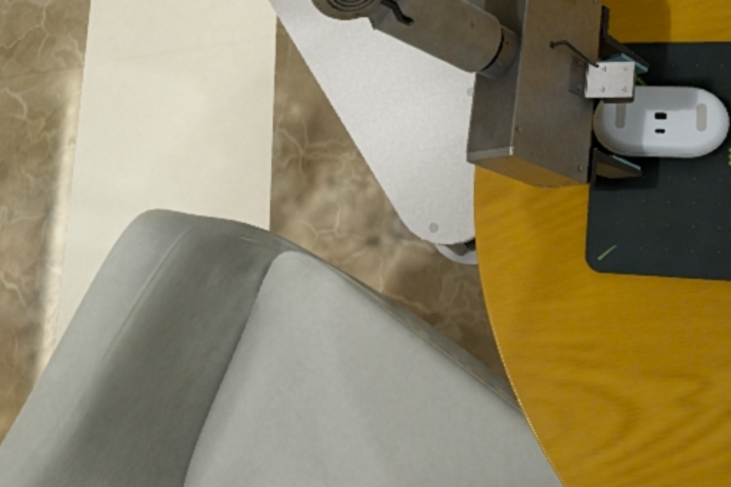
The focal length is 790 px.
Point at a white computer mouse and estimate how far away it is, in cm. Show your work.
Pixel: (672, 125)
Opposite edges: (593, 122), (729, 122)
Size in pixels = 729 - 593 = 136 px
Physical size ≈ 10.8 cm
Depth = focal length · physical size / size in pixels = 790 · 10.8 / 136 = 62.7 cm
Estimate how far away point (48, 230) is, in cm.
168.6
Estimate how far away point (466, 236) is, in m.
1.041
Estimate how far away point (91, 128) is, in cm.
173.2
